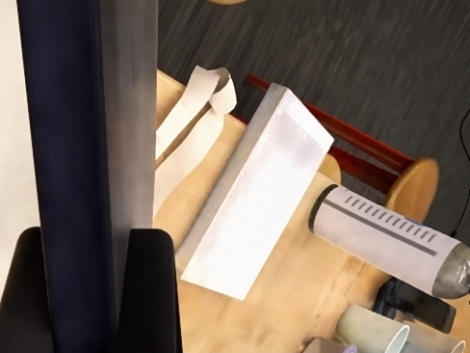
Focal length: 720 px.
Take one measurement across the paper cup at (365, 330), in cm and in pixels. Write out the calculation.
Actual size ~ 11.6 cm
Edges: (342, 314), (398, 352)
Size in pixels = sqrt((398 - 342)**2 + (352 - 314)**2) = 68 px
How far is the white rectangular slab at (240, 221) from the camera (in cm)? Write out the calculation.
Actual size ~ 21.1 cm
Edges: (204, 286), (305, 107)
Size in pixels = sqrt((305 - 204)**2 + (286 - 107)**2) = 206 px
Depth = focal length * actual size / size in pixels = 720 * 21.1 / 206 = 73.7 cm
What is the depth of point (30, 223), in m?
0.445
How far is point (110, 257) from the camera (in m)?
0.062
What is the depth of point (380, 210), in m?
0.865
